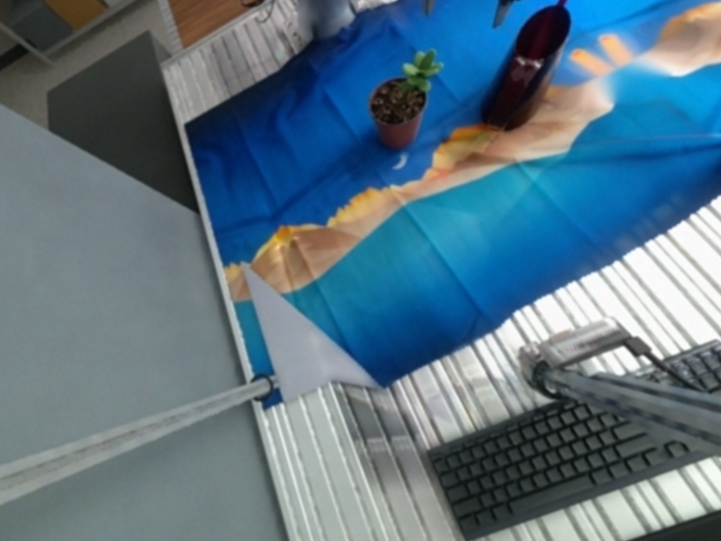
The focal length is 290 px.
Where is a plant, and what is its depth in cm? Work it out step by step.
Position in the image: (387, 105)
Edge pixels: (377, 85), (426, 104)
Apparent span = √((426 − 377)² + (104 − 85)²) = 53 px
Actual span ≈ 10.4 cm
Distance = focal length × actual span ÷ apparent span = 290 × 10.4 ÷ 53 = 56.9 cm
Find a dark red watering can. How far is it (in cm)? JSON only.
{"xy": [537, 49], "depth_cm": 57.3}
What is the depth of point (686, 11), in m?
0.563
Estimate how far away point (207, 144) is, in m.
0.774
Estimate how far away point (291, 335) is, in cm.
56.8
